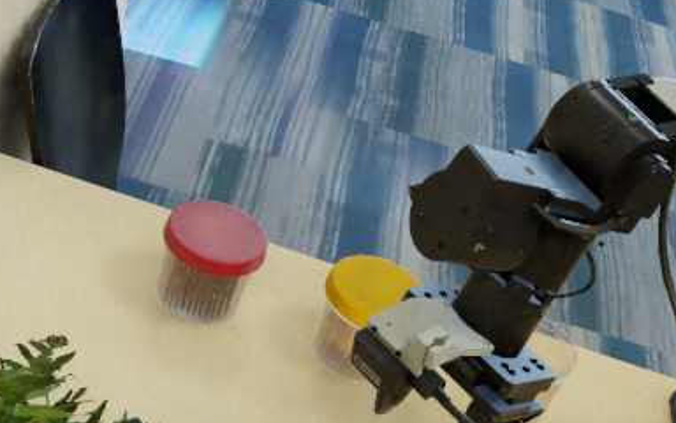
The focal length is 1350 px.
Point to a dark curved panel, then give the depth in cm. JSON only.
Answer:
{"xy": [83, 43], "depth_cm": 151.4}

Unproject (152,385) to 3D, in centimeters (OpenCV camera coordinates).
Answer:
(-15.4, 14.4, 112.7)

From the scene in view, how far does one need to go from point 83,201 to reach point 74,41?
0.26 m

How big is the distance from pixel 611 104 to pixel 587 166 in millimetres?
43

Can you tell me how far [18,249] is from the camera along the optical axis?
3.979 ft

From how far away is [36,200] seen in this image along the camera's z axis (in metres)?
1.28

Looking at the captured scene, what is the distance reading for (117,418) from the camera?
3.555ft

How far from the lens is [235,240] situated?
1.19 m

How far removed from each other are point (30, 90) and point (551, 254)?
62.9 cm

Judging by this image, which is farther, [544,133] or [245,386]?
[245,386]

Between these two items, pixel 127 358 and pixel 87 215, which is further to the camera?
pixel 87 215

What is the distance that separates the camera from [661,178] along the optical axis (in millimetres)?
823

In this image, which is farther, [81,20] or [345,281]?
[81,20]

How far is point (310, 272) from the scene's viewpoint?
132.1 cm

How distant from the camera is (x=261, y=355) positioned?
120.0 centimetres

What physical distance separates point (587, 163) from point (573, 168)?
0.02 metres

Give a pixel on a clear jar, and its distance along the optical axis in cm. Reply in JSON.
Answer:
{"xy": [215, 307], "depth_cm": 119.4}

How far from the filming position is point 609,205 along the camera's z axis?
82.8cm

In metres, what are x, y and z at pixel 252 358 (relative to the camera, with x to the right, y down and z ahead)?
(-0.075, 0.129, 1.192)
